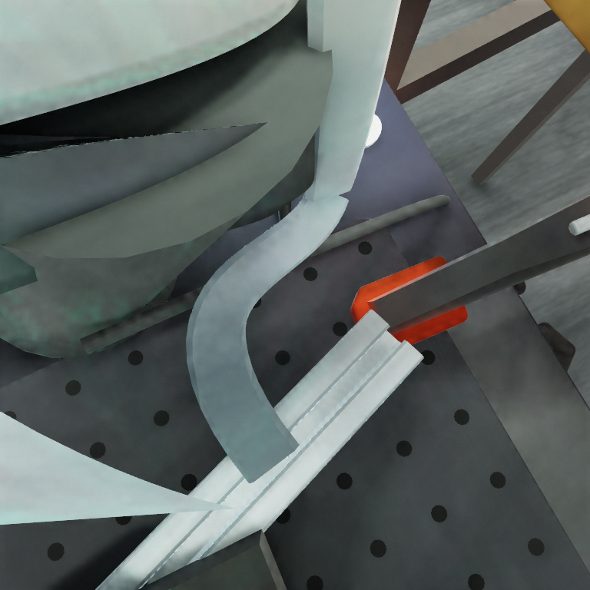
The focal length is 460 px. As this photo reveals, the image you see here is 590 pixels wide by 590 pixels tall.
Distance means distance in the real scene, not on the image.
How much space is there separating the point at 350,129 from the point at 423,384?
11.3cm

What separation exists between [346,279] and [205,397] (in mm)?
102

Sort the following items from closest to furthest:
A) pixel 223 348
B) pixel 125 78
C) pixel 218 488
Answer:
pixel 125 78
pixel 223 348
pixel 218 488

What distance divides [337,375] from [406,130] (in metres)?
0.133

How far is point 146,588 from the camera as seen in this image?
13.9 centimetres

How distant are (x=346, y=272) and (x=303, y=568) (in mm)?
112

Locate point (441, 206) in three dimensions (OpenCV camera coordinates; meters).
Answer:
(0.067, -0.041, 0.212)

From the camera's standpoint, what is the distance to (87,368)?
0.181 m

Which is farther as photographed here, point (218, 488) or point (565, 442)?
point (565, 442)

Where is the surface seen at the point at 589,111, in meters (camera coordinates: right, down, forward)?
(0.736, -0.458, 1.157)

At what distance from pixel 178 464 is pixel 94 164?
5.49 inches

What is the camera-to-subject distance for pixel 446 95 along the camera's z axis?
1.155m

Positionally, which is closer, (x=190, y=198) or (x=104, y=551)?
(x=190, y=198)

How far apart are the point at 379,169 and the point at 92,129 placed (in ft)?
0.555

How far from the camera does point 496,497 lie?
6.79 inches

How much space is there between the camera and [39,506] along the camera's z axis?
0.259 ft

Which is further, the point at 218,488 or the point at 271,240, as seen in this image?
the point at 218,488

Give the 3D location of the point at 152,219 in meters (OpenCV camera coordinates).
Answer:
(-0.021, -0.011, 0.068)

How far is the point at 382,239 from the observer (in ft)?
0.642

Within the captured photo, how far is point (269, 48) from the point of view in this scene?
0.075m

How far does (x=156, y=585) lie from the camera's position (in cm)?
13.6

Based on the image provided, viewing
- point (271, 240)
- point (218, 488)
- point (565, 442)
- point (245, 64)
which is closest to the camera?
point (245, 64)

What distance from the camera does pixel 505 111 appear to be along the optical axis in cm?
115.0
